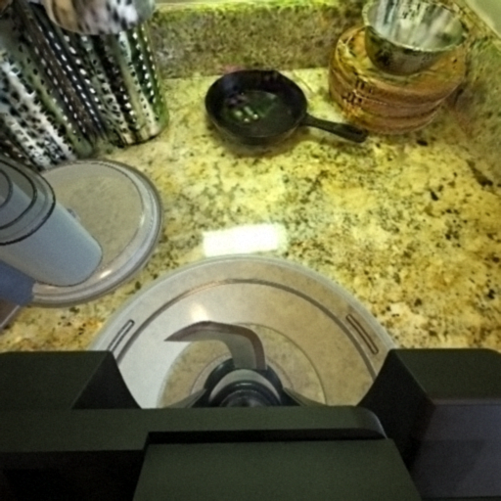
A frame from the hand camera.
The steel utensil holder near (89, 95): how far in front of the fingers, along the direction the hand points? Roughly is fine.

Approx. 0.31 m

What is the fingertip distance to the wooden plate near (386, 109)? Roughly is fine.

Approx. 0.44 m

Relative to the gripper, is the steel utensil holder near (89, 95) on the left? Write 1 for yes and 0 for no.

1

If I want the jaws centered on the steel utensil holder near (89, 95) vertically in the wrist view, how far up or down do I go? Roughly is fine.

0.16 m up

